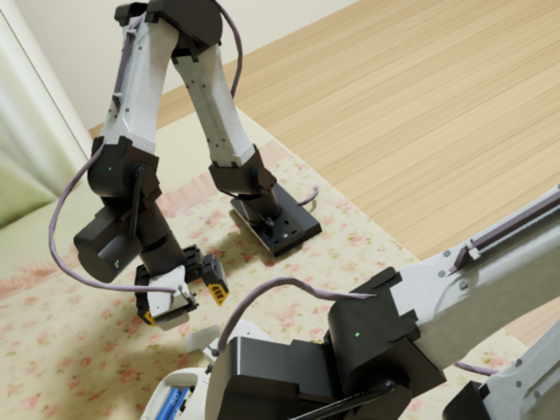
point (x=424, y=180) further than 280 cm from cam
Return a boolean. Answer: false
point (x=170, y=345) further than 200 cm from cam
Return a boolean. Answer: false
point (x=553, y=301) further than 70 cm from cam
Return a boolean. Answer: true
